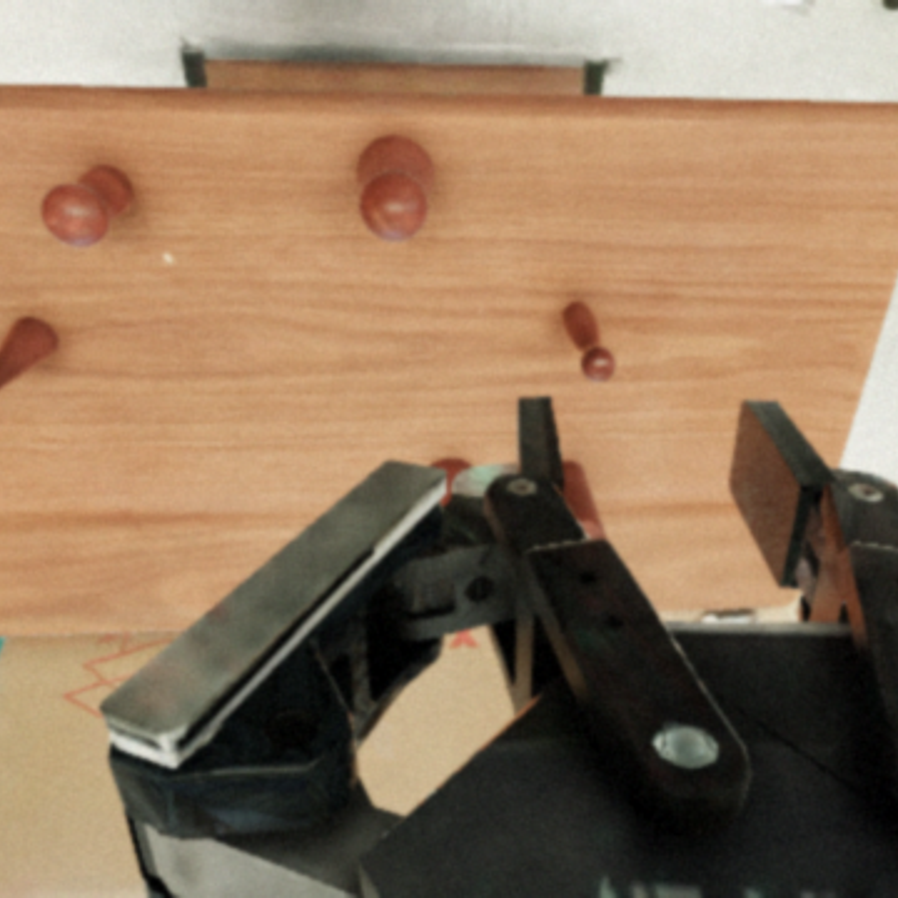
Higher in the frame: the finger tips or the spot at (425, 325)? The spot at (425, 325)
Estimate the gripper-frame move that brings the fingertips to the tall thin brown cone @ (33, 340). 27.5 cm to the left, 6.2 cm down, 24.2 cm forward
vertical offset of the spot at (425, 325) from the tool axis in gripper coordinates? 6.5 cm down
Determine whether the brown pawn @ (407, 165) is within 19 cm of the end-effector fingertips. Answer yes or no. No
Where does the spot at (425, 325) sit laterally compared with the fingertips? 7.3 cm to the left
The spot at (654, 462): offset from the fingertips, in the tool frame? 6.8 cm to the right, 16.4 cm down, 30.4 cm forward
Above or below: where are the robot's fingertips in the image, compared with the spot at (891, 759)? Above
